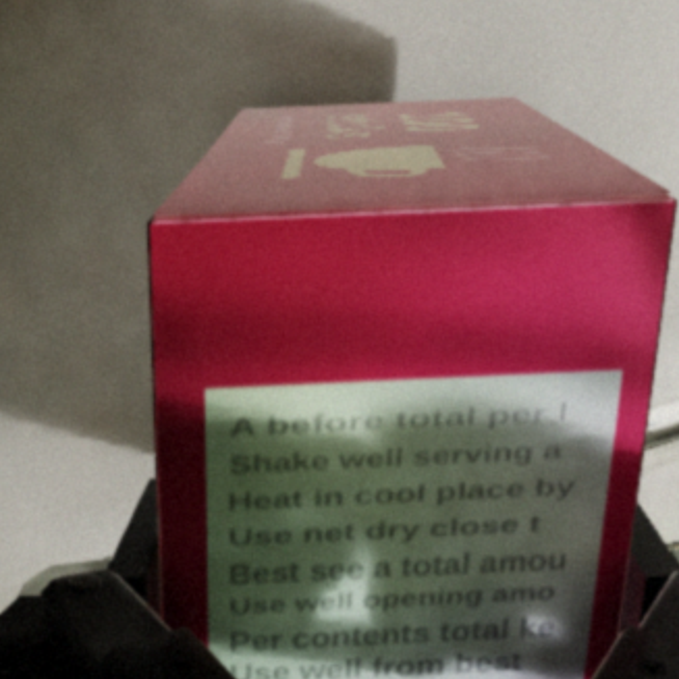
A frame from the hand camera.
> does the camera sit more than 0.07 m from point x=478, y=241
yes
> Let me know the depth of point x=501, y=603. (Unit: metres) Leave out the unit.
0.16
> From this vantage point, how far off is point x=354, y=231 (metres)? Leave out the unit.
0.15
